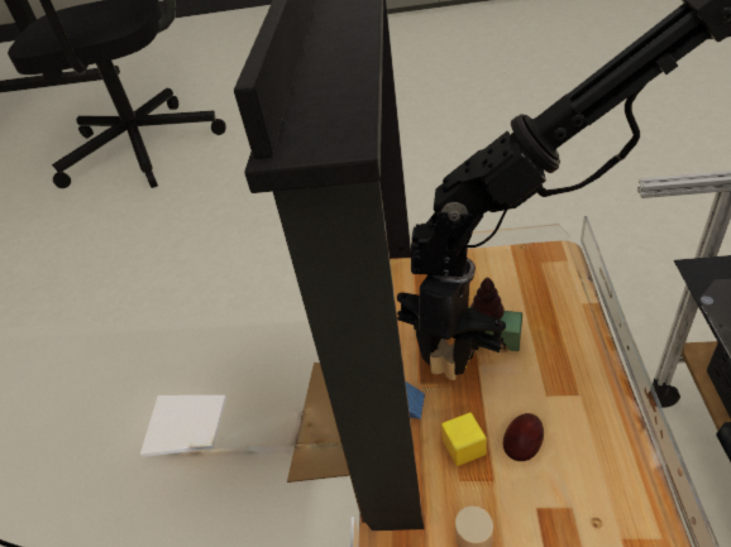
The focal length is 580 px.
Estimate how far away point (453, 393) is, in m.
0.572
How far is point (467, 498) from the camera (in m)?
0.493
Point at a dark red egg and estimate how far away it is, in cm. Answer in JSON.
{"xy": [528, 433], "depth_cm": 51.2}
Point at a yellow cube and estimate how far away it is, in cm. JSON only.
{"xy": [462, 435], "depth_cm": 50.6}
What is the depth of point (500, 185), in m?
0.406
